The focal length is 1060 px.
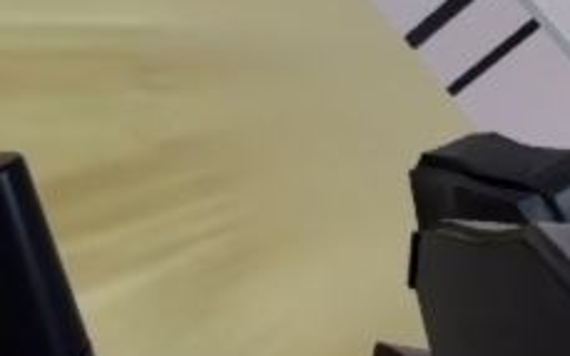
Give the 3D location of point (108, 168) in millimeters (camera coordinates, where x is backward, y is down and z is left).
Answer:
(-488, -4, 82)

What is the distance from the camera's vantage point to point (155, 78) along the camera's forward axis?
1.948ft

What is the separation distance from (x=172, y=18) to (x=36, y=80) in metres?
0.20

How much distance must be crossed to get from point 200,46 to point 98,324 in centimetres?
31.0

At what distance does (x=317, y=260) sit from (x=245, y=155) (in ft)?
0.24

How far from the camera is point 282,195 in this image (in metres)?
0.63

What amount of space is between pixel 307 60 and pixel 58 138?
0.40 metres

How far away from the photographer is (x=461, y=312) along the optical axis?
8.2 centimetres

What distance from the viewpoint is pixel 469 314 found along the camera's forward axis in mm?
80

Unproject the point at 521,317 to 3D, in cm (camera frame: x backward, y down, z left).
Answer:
(-7.0, 0.9, -1.5)

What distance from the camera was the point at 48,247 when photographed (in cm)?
15.2

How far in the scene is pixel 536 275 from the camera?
0.07 metres

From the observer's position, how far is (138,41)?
60.9 cm

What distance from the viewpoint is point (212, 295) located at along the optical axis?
48.8 centimetres

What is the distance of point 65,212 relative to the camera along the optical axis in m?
0.44

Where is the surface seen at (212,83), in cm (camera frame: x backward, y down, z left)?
(-65.5, -5.9, 4.5)
